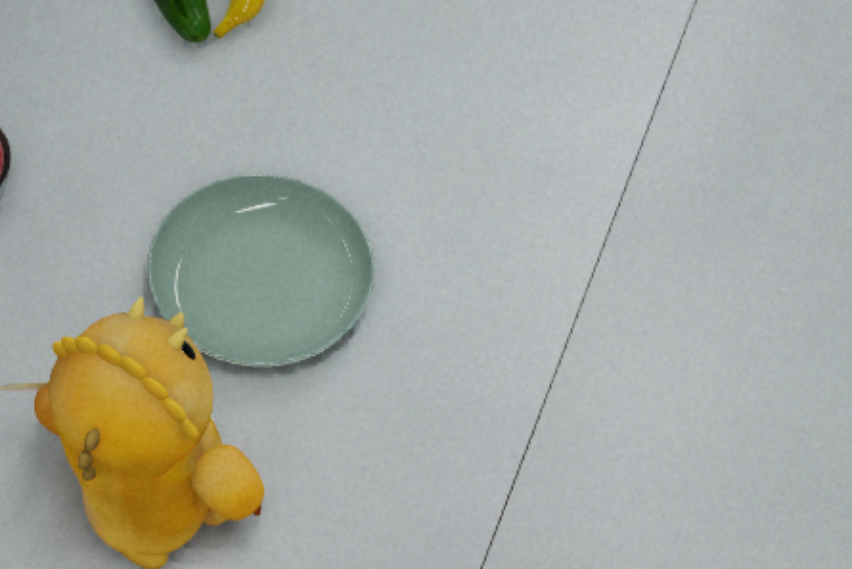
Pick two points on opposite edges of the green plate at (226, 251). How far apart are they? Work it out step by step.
Actual span ≈ 19.9 cm
Edge pixels: (147, 270), (375, 270)
Span in the image = 375 − 147 = 228 px
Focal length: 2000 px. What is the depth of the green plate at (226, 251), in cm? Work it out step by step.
Distance from the camera = focal length × actual span / span in the image = 2000 × 19.9 / 228 = 174.6 cm
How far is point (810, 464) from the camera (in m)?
1.768
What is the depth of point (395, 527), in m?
1.669
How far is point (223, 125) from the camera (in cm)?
187.3
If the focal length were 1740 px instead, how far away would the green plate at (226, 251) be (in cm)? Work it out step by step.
Distance from the camera = focal length × actual span / span in the image = 1740 × 19.9 / 228 = 151.9 cm
